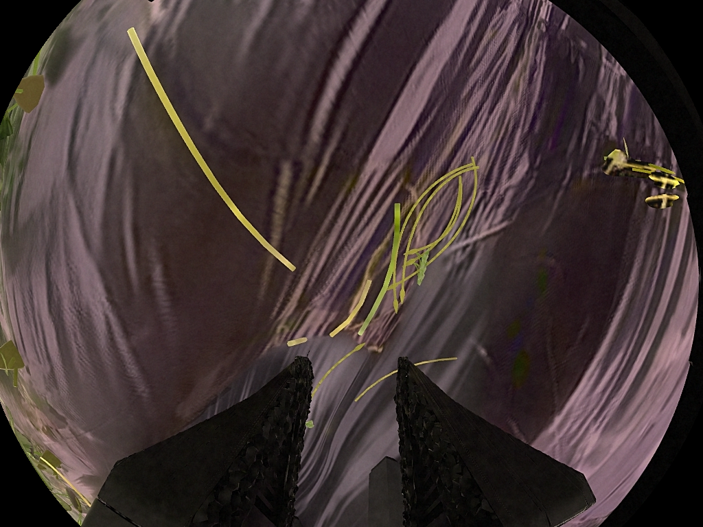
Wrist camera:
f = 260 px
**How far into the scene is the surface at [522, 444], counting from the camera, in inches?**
1.3 inches.

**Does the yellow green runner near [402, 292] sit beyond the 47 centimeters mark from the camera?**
No.

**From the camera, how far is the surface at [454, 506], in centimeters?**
3.0 centimeters.

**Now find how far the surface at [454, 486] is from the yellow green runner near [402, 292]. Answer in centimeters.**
33.7 centimeters.

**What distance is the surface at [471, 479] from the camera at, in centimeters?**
2.9 centimeters.

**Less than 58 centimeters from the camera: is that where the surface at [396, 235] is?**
Yes.

